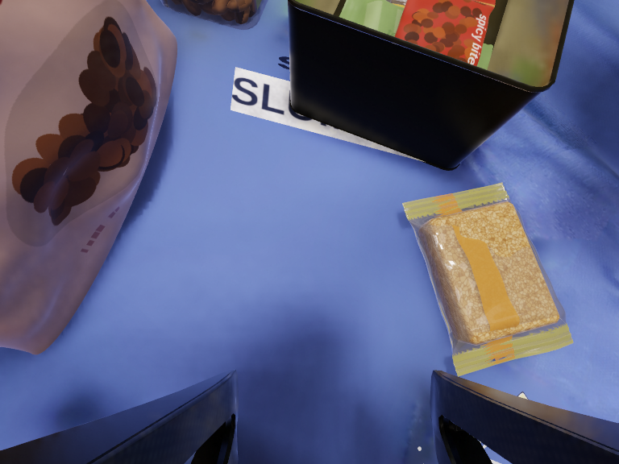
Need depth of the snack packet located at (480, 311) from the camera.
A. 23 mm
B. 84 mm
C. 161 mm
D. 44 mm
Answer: C
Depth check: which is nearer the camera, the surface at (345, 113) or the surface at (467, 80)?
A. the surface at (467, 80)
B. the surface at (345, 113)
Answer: A
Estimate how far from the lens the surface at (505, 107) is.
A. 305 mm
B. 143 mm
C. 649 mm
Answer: B
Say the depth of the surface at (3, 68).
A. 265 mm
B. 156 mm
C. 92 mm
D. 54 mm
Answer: C
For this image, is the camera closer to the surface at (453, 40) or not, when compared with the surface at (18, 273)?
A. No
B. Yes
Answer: A
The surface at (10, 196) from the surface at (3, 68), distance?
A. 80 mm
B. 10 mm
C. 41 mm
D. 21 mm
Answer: C
